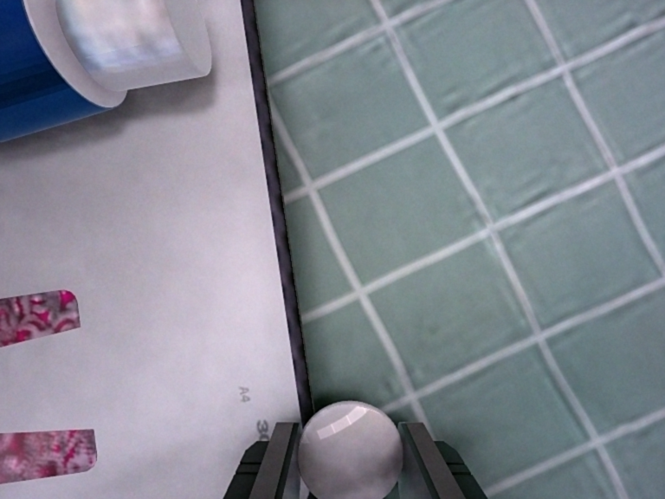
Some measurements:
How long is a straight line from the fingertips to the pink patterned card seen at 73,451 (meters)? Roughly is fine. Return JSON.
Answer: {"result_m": 0.09}
